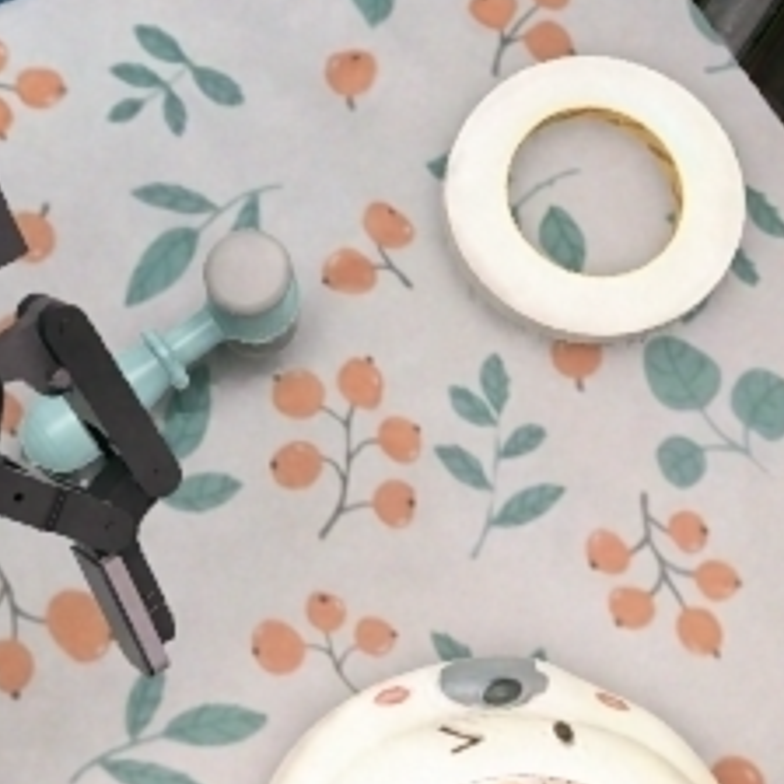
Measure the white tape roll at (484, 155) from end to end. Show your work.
Physical size ≈ 12.8 cm
Edge pixels: (458, 133), (727, 268)
Size in pixels = √((727 − 458)² + (268 − 133)²) = 301 px
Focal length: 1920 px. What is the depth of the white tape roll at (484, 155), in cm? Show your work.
Depth = focal length × physical size / size in pixels = 1920 × 12.8 / 301 = 81.6 cm
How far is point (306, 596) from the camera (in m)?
0.766
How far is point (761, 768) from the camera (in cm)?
76.0
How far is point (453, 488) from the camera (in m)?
0.787
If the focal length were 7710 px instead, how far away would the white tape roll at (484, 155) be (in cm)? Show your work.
Depth = focal length × physical size / size in pixels = 7710 × 12.8 / 301 = 327.9 cm
